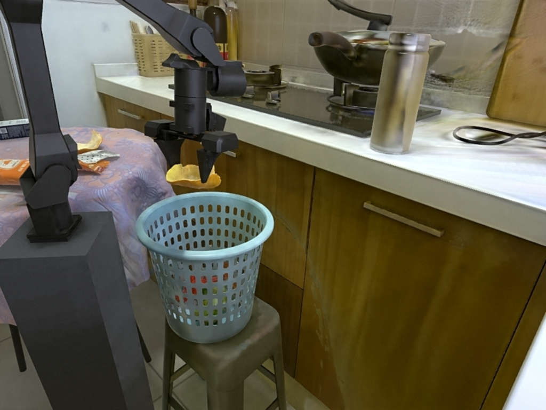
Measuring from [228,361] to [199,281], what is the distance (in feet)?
0.666

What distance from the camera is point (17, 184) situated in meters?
0.752

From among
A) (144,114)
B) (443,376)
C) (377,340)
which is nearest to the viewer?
(443,376)

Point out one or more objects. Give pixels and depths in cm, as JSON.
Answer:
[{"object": "fruit peel", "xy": [179, 178], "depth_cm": 73.0}, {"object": "stool", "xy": [233, 360], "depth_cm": 77.8}, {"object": "flask", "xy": [413, 56], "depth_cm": 59.3}, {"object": "black wok", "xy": [342, 66], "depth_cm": 87.4}, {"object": "light blue basket", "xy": [177, 321], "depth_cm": 78.1}]

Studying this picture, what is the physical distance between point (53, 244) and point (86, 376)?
0.909ft

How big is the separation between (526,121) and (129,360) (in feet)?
3.644

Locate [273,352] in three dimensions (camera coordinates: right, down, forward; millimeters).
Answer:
(1, 357, 891)

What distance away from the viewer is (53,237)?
23.09 inches

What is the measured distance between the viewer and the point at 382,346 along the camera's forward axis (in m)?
0.783

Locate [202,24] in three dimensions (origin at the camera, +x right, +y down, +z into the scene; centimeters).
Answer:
(-11.4, -29.5, 59.8)

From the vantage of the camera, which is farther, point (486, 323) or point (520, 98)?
point (520, 98)

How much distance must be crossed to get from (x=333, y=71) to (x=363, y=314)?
585mm

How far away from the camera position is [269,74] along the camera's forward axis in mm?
1216

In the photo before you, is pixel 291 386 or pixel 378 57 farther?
pixel 291 386

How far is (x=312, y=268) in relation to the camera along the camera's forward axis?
86.5 centimetres

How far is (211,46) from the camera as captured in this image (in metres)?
0.615

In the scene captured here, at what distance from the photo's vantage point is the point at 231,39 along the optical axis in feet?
5.286

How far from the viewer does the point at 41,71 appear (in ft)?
1.650
